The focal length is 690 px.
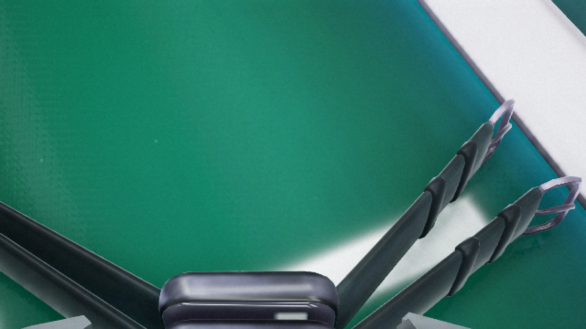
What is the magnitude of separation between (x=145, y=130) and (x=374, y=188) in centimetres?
7.6

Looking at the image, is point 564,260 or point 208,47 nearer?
point 564,260

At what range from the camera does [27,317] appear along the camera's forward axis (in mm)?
187

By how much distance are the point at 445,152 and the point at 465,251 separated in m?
0.057

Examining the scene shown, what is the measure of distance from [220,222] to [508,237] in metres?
0.083

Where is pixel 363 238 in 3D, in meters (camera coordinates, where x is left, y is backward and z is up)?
(-0.021, -0.204, -0.022)

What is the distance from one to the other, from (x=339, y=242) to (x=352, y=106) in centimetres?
5.1

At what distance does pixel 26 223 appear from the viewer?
0.172 meters

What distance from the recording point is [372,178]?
21.6cm

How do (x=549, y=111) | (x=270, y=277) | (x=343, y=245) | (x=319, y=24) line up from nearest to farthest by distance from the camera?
(x=270, y=277) → (x=343, y=245) → (x=549, y=111) → (x=319, y=24)

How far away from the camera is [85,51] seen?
23.9 cm

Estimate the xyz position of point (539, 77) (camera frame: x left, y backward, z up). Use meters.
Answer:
(-0.085, -0.236, 0.030)

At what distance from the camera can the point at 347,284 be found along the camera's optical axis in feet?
0.535

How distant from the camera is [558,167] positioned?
217 mm

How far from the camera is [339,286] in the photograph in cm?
16.3

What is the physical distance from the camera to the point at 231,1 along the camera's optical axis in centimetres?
25.5

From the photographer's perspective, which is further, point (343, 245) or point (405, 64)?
point (405, 64)
